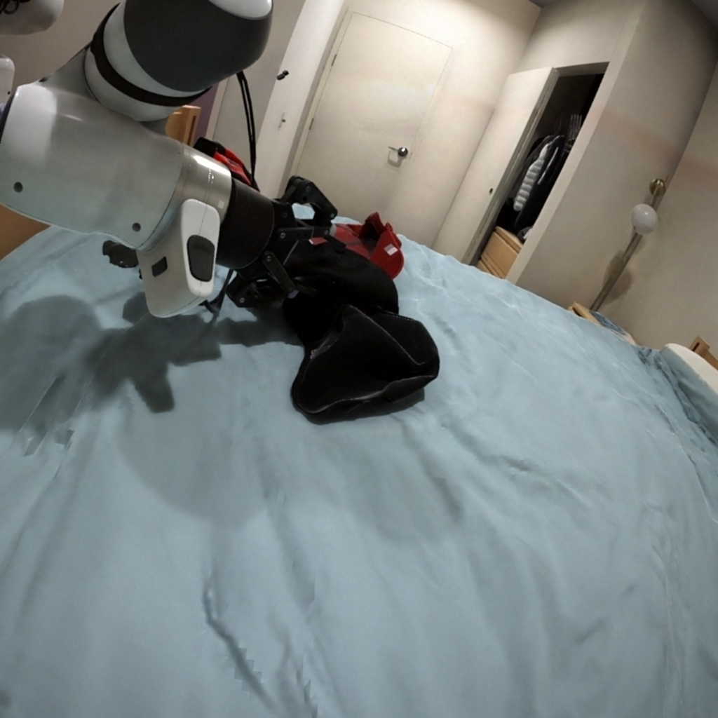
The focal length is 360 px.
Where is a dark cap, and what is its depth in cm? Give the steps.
Location: (336, 330)
Endpoints: (305, 349), (431, 335)
Apparent span = √((431 - 305)² + (349 - 335)²) = 127 px
True span ≈ 15.5 cm
Distance = focal length × true span / apparent span = 360 × 15.5 / 127 = 43.9 cm
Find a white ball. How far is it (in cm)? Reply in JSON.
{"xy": [646, 226], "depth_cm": 130.7}
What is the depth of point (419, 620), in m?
0.22
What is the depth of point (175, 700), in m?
0.12
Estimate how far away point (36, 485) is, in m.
0.17
